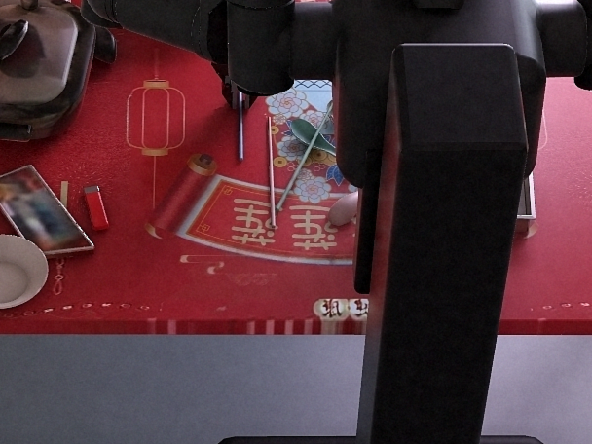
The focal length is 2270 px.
What's the z-distance of the point at column 492, row 167 from the camera? [feet] Roughly is fine.
Around 9 feet
Distance of the small white dish @ column 20, row 261 from the lens? [feet] Roughly is fine.
Around 11 feet
Under 5 feet from the camera, the lidded pot @ column 54, row 112?
Nope
What depth does the camera see the point at column 245, row 342 at? [feet] Roughly is fine.
Around 14 feet
